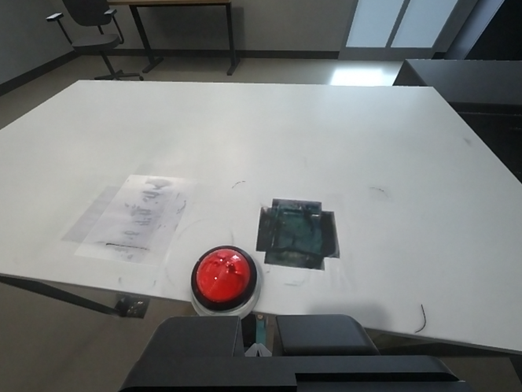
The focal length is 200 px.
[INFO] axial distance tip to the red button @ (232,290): 12 centimeters
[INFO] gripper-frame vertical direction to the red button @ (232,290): down
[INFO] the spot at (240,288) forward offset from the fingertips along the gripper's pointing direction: 13 centimeters
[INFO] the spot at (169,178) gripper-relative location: left: 21 centimeters, up: 8 centimeters, forward: 38 centimeters
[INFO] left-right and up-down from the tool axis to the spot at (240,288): left: 2 centimeters, down: 5 centimeters
